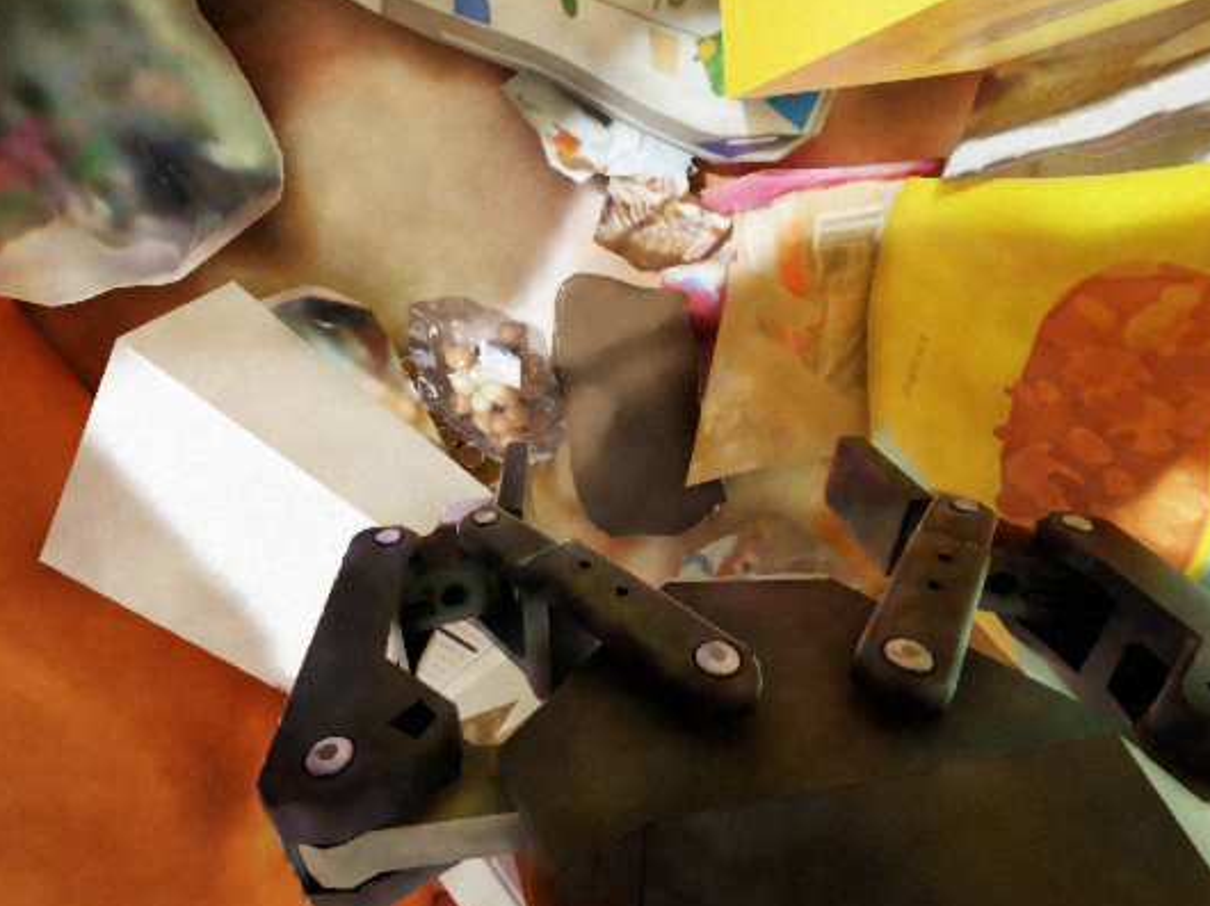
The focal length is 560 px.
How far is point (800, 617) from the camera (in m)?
0.09
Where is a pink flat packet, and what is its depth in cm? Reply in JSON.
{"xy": [765, 185], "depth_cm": 20.7}
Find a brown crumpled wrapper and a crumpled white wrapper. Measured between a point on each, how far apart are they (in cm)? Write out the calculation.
Brown crumpled wrapper: pixel (642, 222), depth ≈ 19.2 cm
Crumpled white wrapper: pixel (560, 117), depth ≈ 17.3 cm
Gap in the image plane ≈ 3.7 cm
Depth gap = 19.2 - 17.3 = 1.9 cm
Total distance = sqrt(gap in the image plane^2 + depth gap^2) = sqrt(3.7^2 + 1.9^2) = 4.2 cm
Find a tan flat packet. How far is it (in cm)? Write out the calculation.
Position in the image: (809, 402)
Edge pixels: (778, 465), (795, 198)
Size in the image = sqrt((795 - 778)^2 + (465 - 198)^2) = 268 px
Physical size ≈ 10.3 cm
Depth = focal length * physical size / size in the image = 560 * 10.3 / 268 = 21.5 cm
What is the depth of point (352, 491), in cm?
16.8
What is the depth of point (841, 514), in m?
0.15
